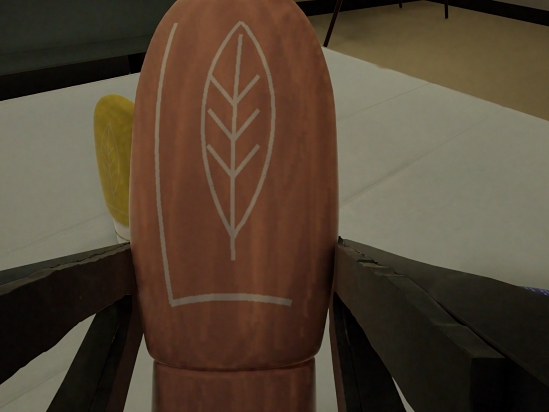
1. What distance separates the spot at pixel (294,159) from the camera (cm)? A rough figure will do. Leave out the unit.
8
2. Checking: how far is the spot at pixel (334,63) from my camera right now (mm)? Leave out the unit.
605
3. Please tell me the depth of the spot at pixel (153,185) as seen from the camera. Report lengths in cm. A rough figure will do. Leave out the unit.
8
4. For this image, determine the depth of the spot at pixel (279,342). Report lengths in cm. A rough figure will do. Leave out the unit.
8
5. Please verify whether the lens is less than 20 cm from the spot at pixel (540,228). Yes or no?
No
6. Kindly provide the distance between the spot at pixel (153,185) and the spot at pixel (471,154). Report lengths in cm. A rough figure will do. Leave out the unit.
39
